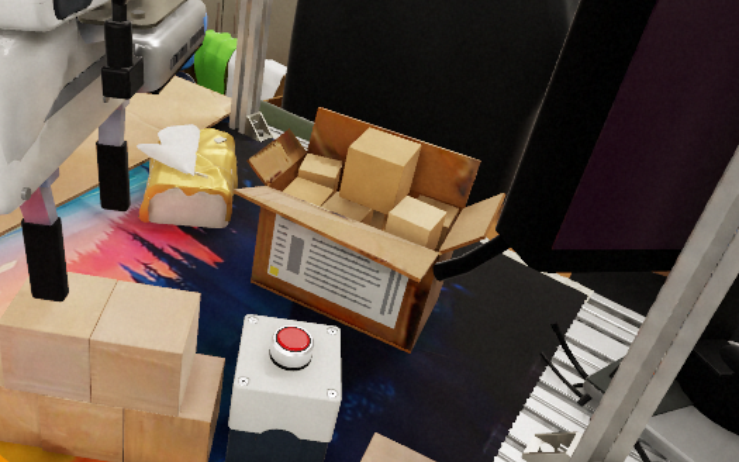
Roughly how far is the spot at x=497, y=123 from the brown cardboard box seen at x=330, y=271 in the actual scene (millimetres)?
794 mm
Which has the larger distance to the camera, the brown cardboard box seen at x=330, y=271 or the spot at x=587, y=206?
The brown cardboard box seen at x=330, y=271
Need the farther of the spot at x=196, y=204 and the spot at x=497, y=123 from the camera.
The spot at x=497, y=123
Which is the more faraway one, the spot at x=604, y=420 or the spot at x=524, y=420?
The spot at x=524, y=420
